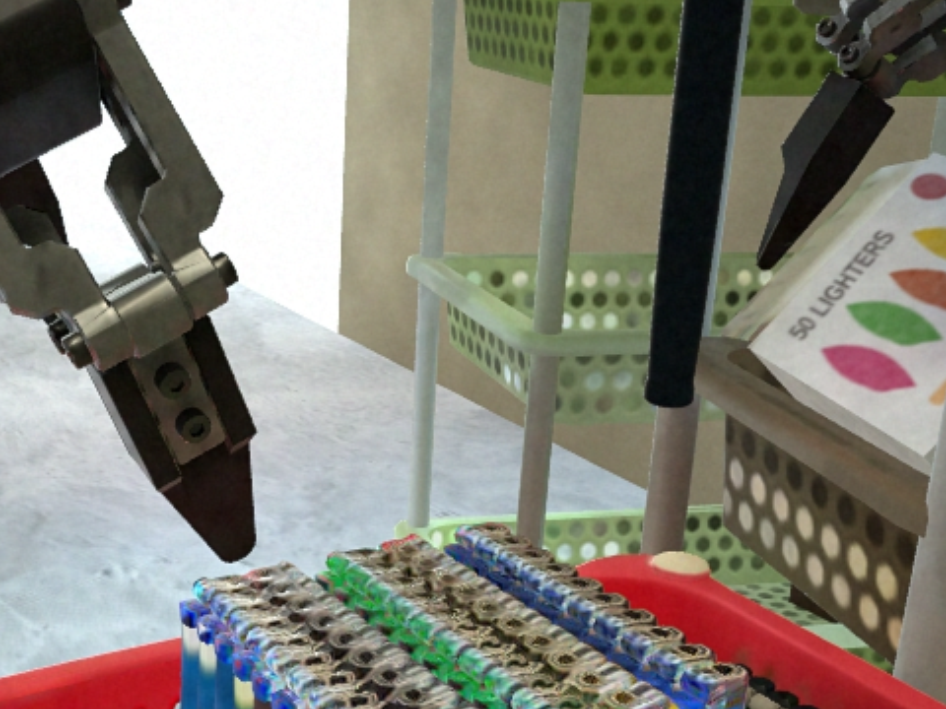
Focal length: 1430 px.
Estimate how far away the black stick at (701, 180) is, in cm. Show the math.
Physical span ≈ 2.8 cm
Opposite edges: (664, 176), (723, 183)
Span in pixels = √((723 − 664)² + (183 − 176)²) = 59 px
Distance from the camera = focal length × physical span ÷ span in pixels = 1430 × 2.8 ÷ 59 = 67.9 cm
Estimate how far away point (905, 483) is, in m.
0.59
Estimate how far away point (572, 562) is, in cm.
139.6
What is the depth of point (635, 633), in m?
0.42
